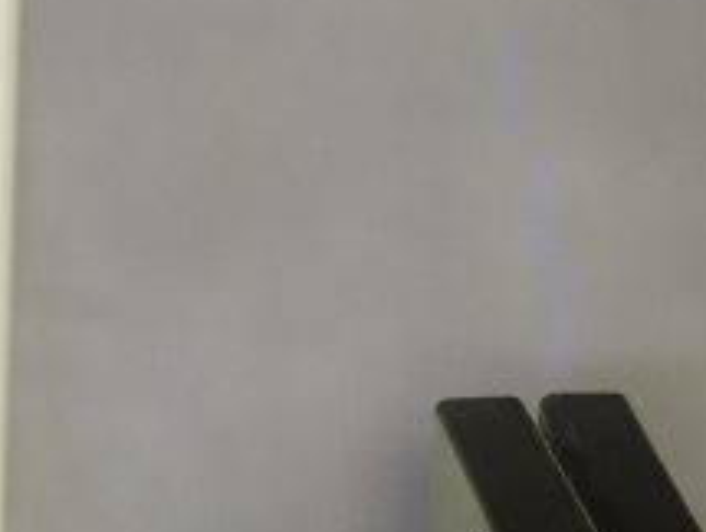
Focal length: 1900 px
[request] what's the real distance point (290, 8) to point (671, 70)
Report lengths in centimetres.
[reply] 4.6
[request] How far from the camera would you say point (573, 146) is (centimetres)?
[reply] 20.9
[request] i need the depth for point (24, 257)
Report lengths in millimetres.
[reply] 176
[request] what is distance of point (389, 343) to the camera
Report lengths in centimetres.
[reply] 18.6
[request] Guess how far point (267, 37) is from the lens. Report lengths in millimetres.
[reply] 203
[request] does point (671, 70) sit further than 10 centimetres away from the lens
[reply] yep
